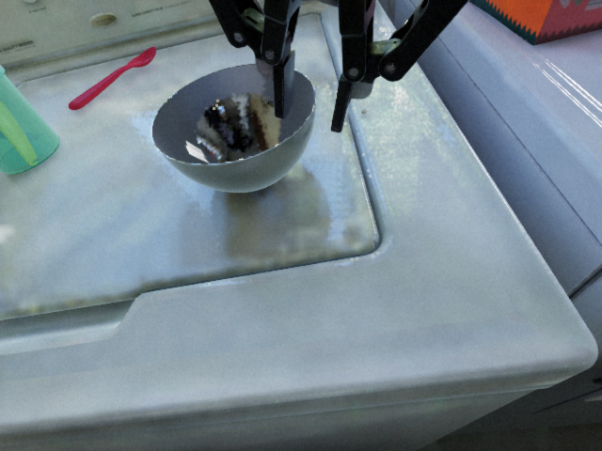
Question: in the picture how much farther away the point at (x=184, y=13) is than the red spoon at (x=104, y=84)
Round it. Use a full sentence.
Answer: The difference in camera distance, the point at (x=184, y=13) minus the red spoon at (x=104, y=84), is 0.08m.

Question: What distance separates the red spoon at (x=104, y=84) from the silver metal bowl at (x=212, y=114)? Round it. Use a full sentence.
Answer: The segment joining the red spoon at (x=104, y=84) and the silver metal bowl at (x=212, y=114) has a length of 0.24m.

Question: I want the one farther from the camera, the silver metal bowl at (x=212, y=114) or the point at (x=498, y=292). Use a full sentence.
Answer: Comparing the silver metal bowl at (x=212, y=114) with the point at (x=498, y=292), the object at greater depth is the silver metal bowl at (x=212, y=114).

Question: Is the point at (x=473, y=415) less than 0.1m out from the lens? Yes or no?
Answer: No

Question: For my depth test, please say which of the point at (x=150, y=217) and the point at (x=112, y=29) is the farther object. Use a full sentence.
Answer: Of the two, the point at (x=150, y=217) and the point at (x=112, y=29), the farther is the point at (x=112, y=29).

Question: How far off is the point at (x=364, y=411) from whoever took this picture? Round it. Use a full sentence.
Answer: The depth of the point at (x=364, y=411) is 0.24m.

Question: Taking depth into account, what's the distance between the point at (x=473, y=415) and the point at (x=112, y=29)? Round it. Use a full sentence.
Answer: In the real scene, the point at (x=473, y=415) and the point at (x=112, y=29) are separated by 0.71m, point to point.

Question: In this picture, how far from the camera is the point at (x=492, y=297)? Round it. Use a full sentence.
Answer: The camera sees the point at (x=492, y=297) at a depth of 0.18m.

